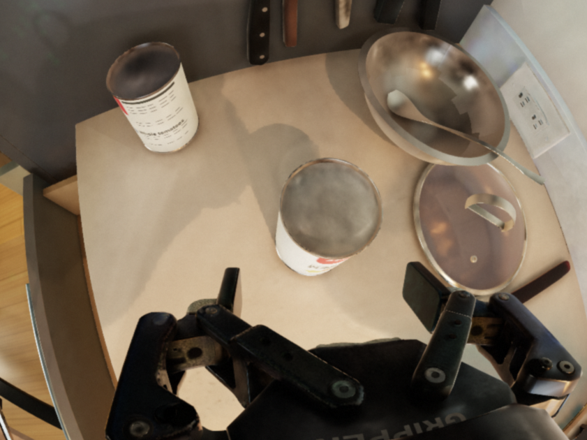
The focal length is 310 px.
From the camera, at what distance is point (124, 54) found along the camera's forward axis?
0.25 metres

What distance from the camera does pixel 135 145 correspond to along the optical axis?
34.0 cm

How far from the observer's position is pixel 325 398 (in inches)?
2.64

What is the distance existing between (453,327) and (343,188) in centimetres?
15.0

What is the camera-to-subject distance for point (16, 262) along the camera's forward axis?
109.3 centimetres

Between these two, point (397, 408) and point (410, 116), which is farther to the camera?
point (410, 116)

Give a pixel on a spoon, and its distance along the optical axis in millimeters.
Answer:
[397, 98], 379 millimeters

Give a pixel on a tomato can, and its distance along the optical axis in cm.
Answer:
(158,96), 24.8 cm

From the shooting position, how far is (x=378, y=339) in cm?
9.8

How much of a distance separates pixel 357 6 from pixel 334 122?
159 millimetres

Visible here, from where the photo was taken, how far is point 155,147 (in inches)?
12.85

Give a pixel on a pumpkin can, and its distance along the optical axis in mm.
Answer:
(341,197), 226 mm

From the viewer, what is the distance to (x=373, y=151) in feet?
1.19

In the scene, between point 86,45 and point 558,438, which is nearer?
point 558,438

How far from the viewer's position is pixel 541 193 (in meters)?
0.38

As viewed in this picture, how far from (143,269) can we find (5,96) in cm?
27.4

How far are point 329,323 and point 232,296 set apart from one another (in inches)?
8.07

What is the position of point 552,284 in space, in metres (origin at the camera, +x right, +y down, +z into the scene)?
(0.373, 0.092, 0.337)

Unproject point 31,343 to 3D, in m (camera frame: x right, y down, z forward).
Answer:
(-1.197, 0.568, 1.001)

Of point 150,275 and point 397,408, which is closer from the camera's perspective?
point 397,408

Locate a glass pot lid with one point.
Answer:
(461, 246)
